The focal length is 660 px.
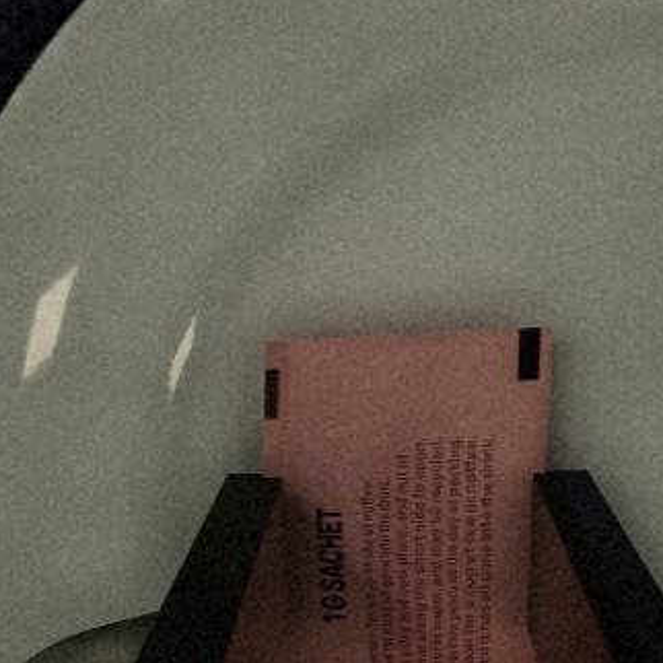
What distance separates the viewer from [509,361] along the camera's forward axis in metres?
0.08

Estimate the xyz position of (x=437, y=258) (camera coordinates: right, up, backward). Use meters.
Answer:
(0.014, 0.010, -0.085)

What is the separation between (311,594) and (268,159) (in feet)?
0.19

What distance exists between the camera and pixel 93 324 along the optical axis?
85mm

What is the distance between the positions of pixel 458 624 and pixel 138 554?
4.4 cm

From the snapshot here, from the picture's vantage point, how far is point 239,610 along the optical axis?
65 millimetres

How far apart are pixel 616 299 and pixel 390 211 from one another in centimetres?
3.2

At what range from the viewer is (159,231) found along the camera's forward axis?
8.2cm

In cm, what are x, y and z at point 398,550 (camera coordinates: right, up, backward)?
(0.9, -2.8, -9.0)

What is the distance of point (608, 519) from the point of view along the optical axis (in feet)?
0.25

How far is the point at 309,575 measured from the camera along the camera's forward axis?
0.09m

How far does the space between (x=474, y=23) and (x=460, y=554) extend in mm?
67

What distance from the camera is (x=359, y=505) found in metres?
0.09

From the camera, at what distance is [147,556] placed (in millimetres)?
98

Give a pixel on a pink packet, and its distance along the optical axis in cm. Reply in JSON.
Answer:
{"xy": [398, 505], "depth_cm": 8.8}
